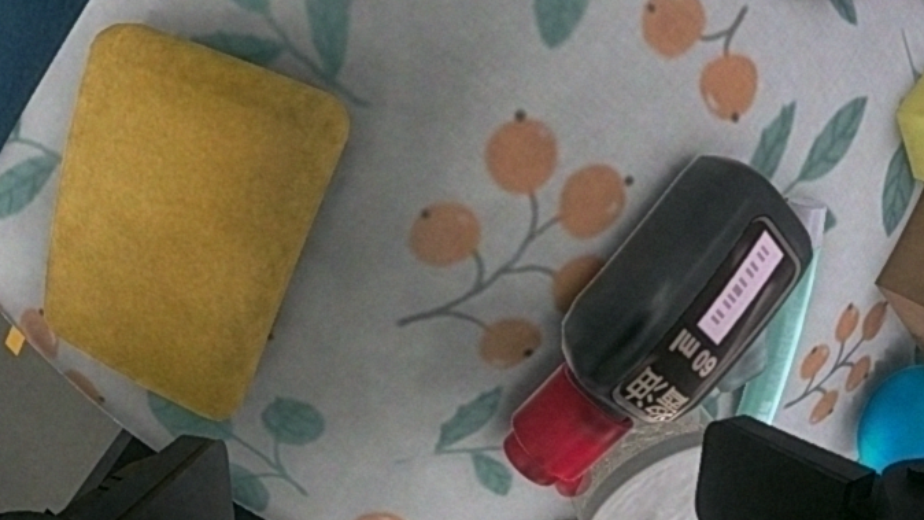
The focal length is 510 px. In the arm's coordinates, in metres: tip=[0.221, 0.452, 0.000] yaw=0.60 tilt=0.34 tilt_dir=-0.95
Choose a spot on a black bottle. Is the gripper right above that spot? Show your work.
Black bottle: at (645, 357)
Spot straight below the gripper: (445, 312)
Error right in the picture ≈ 0.049 m
Error up in the picture ≈ 0.001 m
Picture right, in the arm's axes = (cos(yaw), sin(yaw)) = (cos(0.60), sin(0.60)) = (0.825, 0.565)
Picture up, in the arm's axes = (-sin(yaw), cos(yaw)) = (-0.565, 0.825)
Move = error right · picture right + error up · picture up = 0.049 · (0.825, 0.565) + 0.001 · (-0.565, 0.825) = (0.040, 0.029) m
Target = tip + move = (0.221, 0.452) + (0.040, 0.029) = (0.261, 0.481) m
Length of the move = √(0.040² + 0.029²) = 0.049 m
Lined up (within 0.02 m)? 0.049 ≥ 0.02, so no
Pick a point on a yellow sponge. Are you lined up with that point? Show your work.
Yellow sponge: at (139, 201)
Spot straight below the gripper: (445, 312)
Error right in the picture ≈ -0.078 m
Error up in the picture ≈ 0.041 m
Picture right, in the arm's axes = (cos(yaw), sin(yaw)) = (cos(0.60), sin(0.60)) = (0.825, 0.565)
Picture up, in the arm's axes = (-sin(yaw), cos(yaw)) = (-0.565, 0.825)
Move = error right · picture right + error up · picture up = -0.078 · (0.825, 0.565) + 0.041 · (-0.565, 0.825) = (-0.088, -0.010) m
Target = tip + move = (0.221, 0.452) + (-0.088, -0.010) = (0.133, 0.442) m
Length of the move = √((-0.088)² + (-0.010)²) = 0.089 m
Lined up (within 0.02 m)? 0.089 ≥ 0.02, so no
